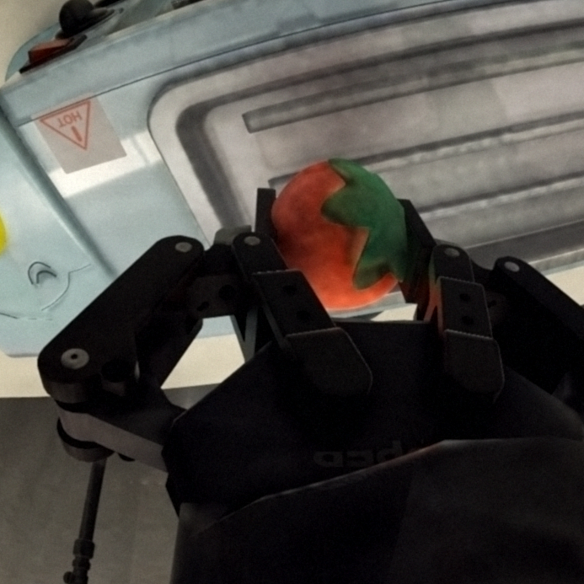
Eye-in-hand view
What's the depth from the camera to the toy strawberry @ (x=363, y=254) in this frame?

In this image, the depth of the toy strawberry @ (x=363, y=254) is roughly 13.1 cm.

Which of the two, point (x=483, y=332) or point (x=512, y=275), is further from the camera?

Given point (x=483, y=332) and point (x=512, y=275), the farther one from the lens is point (x=512, y=275).

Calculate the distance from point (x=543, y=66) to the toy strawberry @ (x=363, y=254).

Measured point to point, point (x=543, y=66) and the toy strawberry @ (x=363, y=254) are 11.7 cm apart.

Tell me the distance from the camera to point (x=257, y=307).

Point (x=257, y=307) has a depth from the camera of 10.4 cm.

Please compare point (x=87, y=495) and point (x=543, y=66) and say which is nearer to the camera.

Point (x=87, y=495) and point (x=543, y=66) differ in depth, and the closer of them is point (x=543, y=66).

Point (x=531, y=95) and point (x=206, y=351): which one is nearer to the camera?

Of point (x=531, y=95) and point (x=206, y=351), the lower depth value goes to point (x=531, y=95).

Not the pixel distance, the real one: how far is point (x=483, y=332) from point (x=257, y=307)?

Measured in 3D, the distance from point (x=483, y=332) to point (x=257, y=307) is 5.0 cm.

